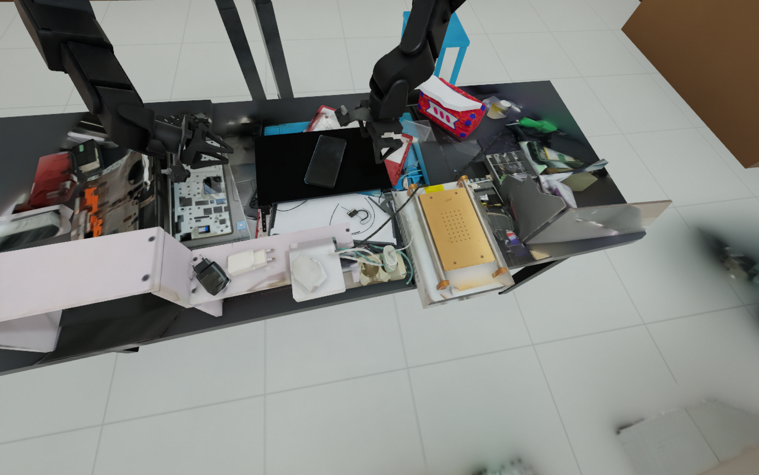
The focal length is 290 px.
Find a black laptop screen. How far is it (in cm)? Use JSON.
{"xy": [293, 155], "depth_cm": 76.8}
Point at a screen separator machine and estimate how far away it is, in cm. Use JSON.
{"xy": [462, 229], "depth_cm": 61.8}
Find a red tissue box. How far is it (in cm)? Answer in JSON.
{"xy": [464, 113], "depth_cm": 82.0}
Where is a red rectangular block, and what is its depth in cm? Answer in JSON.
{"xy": [51, 184], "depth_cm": 68.9}
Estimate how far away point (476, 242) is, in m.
0.607
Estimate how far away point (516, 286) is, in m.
1.308
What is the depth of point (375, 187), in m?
0.744
